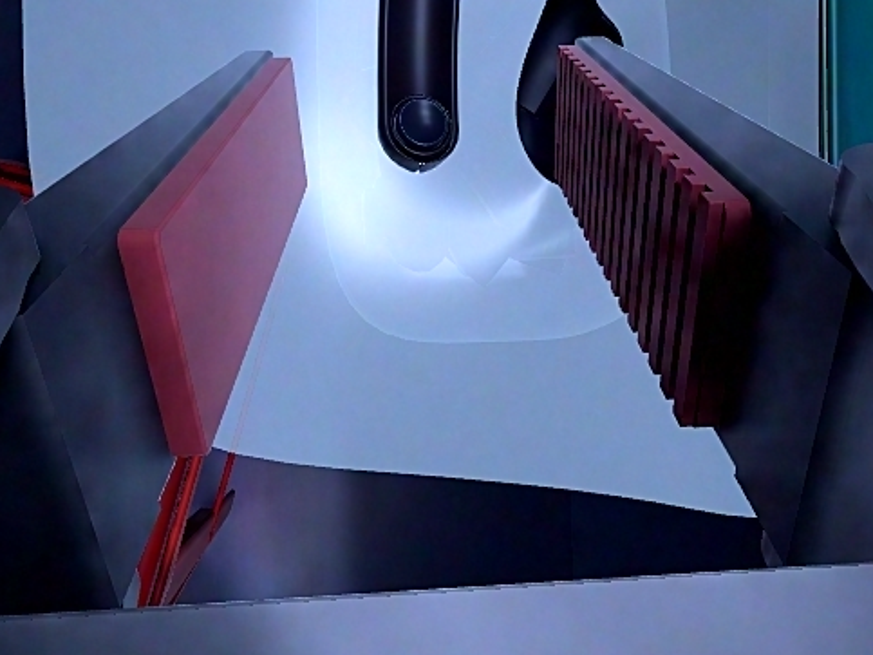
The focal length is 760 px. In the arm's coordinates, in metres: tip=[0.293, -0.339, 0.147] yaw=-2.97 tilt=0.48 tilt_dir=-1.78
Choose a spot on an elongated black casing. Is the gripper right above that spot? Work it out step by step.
Elongated black casing: at (431, 55)
Where the gripper would land: (358, 194)
Offset right in the picture: about 0.026 m
Offset up in the picture: about 0.042 m
Picture right, in the arm's axes = (cos(yaw), sin(yaw)) = (cos(-2.97), sin(-2.97)) = (-0.985, -0.171)
Picture up, in the arm's axes = (-sin(yaw), cos(yaw)) = (0.171, -0.985)
Move = offset right * picture right + offset up * picture up = 0.026 * (-0.985, -0.171) + 0.042 * (0.171, -0.985) = (-0.018, -0.046) m
Target = tip + move = (0.293, -0.339) + (-0.018, -0.046) = (0.275, -0.385) m
Distance to move = sqrt((-0.018)^2 + (-0.046)^2) = 0.049 m
Lined up (within 0.02 m)? 0.049 >= 0.02, so no
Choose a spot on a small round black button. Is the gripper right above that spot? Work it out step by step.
Small round black button: at (411, 127)
Where the gripper would land: (358, 194)
Offset right in the picture: about 0.016 m
Offset up in the picture: about 0.017 m
Picture right, in the arm's axes = (cos(yaw), sin(yaw)) = (cos(-2.97), sin(-2.97)) = (-0.985, -0.171)
Picture up, in the arm's axes = (-sin(yaw), cos(yaw)) = (0.171, -0.985)
Move = offset right * picture right + offset up * picture up = 0.016 * (-0.985, -0.171) + 0.017 * (0.171, -0.985) = (-0.013, -0.019) m
Target = tip + move = (0.293, -0.339) + (-0.013, -0.019) = (0.280, -0.358) m
Distance to move = sqrt((-0.013)^2 + (-0.019)^2) = 0.023 m
Lined up (within 0.02 m)? 0.023 >= 0.02, so no
